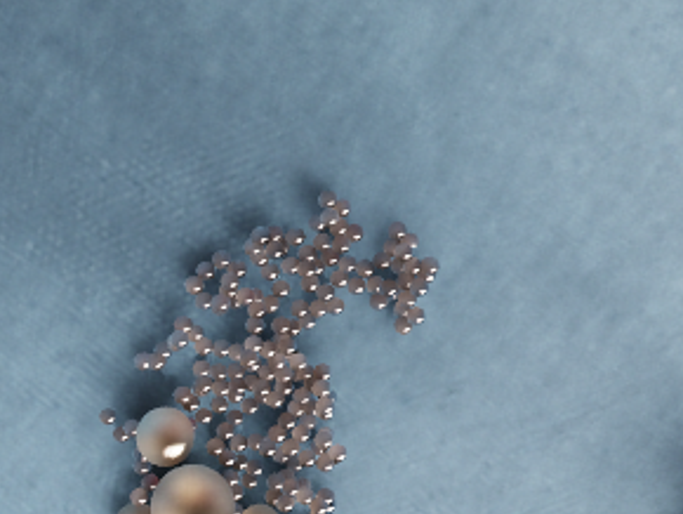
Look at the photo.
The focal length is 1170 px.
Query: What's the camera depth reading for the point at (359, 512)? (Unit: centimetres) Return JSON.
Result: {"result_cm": 12.4}
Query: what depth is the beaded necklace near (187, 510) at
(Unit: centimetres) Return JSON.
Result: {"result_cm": 11.5}
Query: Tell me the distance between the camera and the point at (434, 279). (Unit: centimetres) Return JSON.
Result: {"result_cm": 11.8}
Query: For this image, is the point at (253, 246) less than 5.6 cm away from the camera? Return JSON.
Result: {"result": false}
